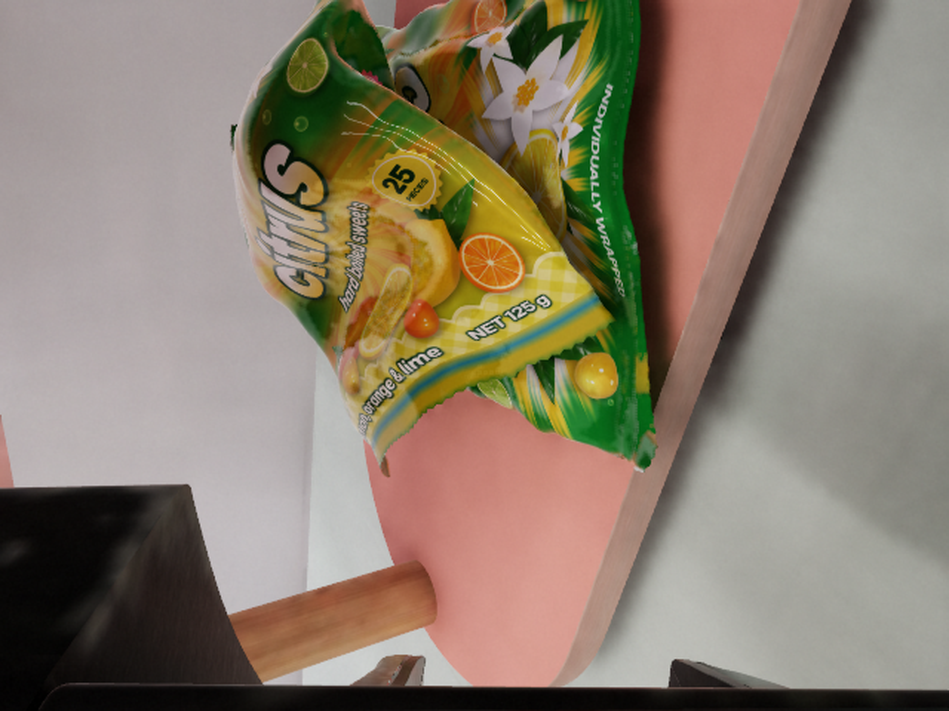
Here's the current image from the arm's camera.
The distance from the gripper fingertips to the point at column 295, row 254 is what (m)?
approximately 0.16 m
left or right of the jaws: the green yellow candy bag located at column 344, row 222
left
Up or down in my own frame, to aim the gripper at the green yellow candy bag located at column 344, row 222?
up
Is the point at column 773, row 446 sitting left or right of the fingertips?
right
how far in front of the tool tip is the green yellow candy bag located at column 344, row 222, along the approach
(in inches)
approximately 5 in
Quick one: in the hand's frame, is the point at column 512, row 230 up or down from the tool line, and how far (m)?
up by 0.05 m
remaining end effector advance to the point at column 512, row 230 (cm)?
approximately 8 cm
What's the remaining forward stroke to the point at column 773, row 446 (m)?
approximately 0.08 m
